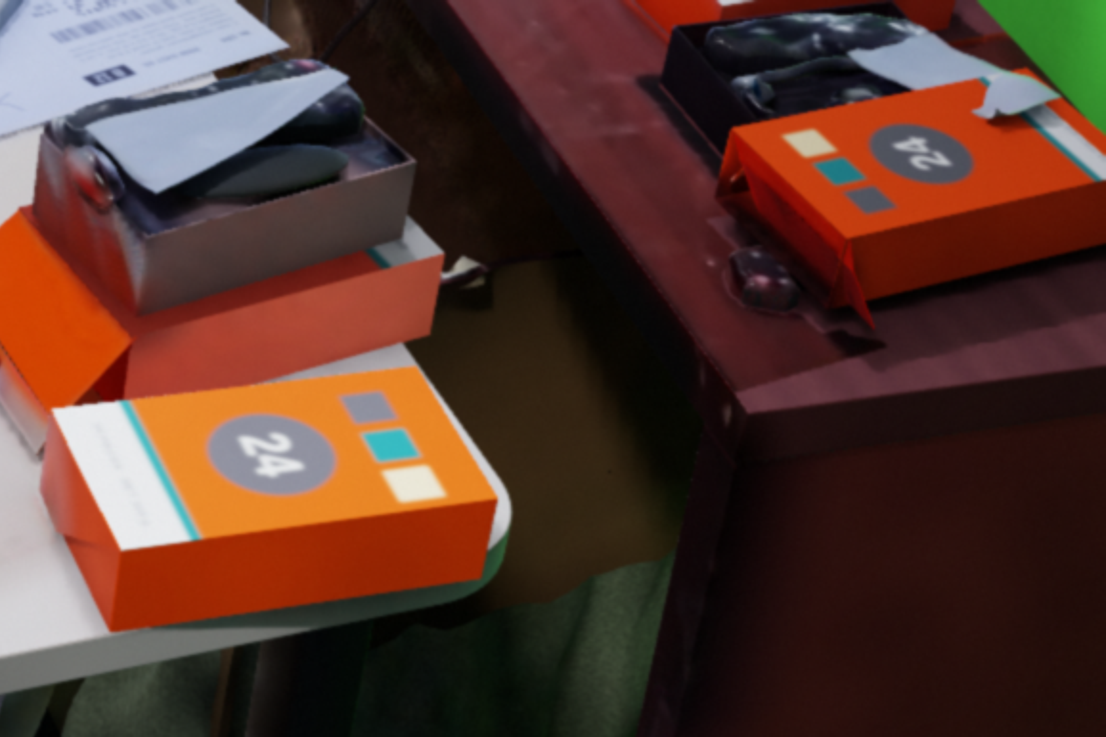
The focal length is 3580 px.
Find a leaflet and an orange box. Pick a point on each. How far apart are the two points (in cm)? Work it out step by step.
Leaflet: pixel (176, 157), depth ≈ 153.0 cm
Orange box: pixel (167, 473), depth ≈ 145.9 cm
Gap in the image plane ≈ 13.5 cm
Depth gap = 153.0 − 145.9 = 7.1 cm
Total distance = √(gap in the image plane² + depth gap²) = √(13.5² + 7.1²) = 15.3 cm
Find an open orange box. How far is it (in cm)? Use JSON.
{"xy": [242, 341], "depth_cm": 156.8}
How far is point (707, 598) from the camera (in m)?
1.773
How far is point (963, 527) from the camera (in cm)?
181.9
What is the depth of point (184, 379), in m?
1.560
